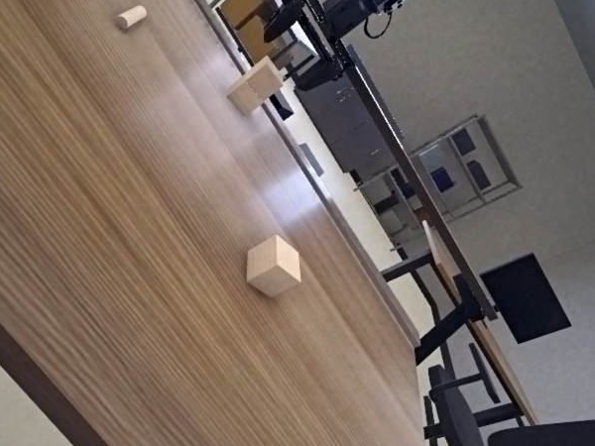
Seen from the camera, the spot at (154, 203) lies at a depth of 20.7 cm.
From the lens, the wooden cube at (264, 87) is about 37.8 cm away.
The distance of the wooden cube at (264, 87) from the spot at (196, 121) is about 11.1 cm.
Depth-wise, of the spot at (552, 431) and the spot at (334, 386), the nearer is the spot at (334, 386).
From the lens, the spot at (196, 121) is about 30.1 cm away.
